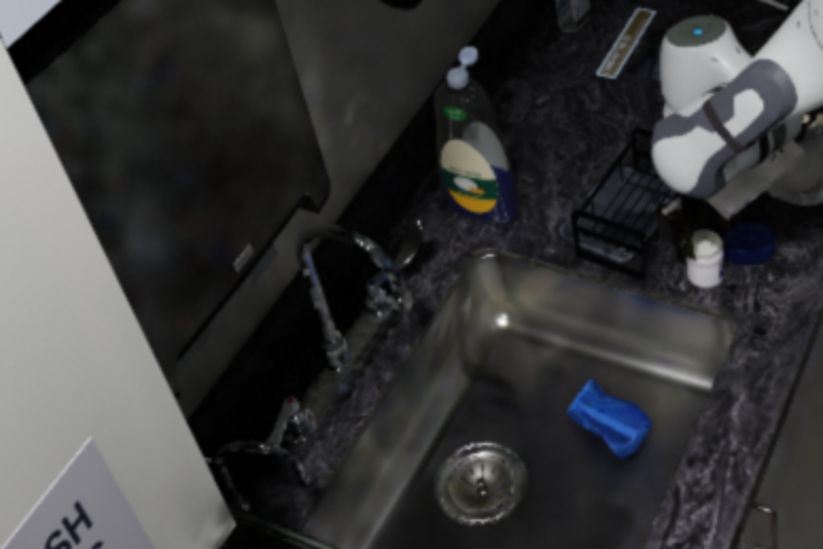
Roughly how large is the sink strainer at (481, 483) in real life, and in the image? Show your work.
Physical span ≈ 8.1 cm
Endpoints: (460, 505), (503, 462)
Span in the image = √((503 − 460)² + (505 − 462)²) = 61 px
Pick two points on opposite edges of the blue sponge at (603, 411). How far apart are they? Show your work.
Physical span ≈ 11.3 cm
Endpoints: (579, 392), (642, 442)
Span in the image = √((642 − 579)² + (442 − 392)²) = 80 px
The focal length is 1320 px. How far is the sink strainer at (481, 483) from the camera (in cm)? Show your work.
Distance = focal length × physical span / span in the image = 1320 × 8.1 / 61 = 175.3 cm
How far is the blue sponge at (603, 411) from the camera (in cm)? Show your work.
Distance = focal length × physical span / span in the image = 1320 × 11.3 / 80 = 186.5 cm
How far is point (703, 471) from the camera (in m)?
1.53
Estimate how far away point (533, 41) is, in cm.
219.2
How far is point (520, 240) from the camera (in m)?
1.85
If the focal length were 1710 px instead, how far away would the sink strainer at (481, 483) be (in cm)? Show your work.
Distance = focal length × physical span / span in the image = 1710 × 8.1 / 61 = 227.1 cm
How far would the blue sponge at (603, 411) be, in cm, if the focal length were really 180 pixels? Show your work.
Distance = focal length × physical span / span in the image = 180 × 11.3 / 80 = 25.4 cm
